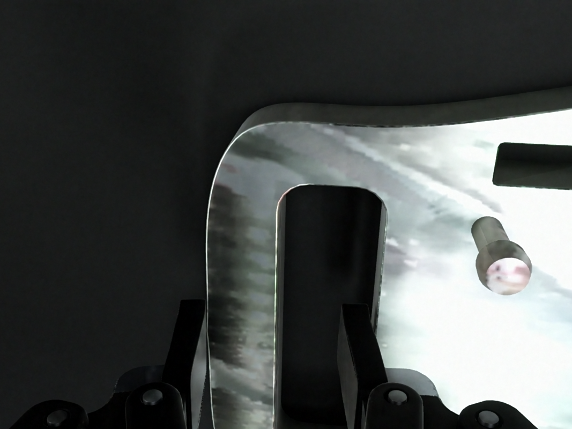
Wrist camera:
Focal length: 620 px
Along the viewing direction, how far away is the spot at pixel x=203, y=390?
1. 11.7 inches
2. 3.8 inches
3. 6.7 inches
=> 3.
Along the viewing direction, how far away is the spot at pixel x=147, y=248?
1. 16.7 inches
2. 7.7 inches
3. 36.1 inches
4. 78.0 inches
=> 2.
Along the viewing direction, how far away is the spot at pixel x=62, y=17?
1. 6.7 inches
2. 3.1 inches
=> 1.
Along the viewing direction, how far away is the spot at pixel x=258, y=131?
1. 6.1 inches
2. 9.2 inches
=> 1.
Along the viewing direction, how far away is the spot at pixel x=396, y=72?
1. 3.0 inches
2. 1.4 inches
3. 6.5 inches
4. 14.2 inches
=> 3.
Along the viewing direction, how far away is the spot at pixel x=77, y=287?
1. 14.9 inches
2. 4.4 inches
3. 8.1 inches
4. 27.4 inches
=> 3.
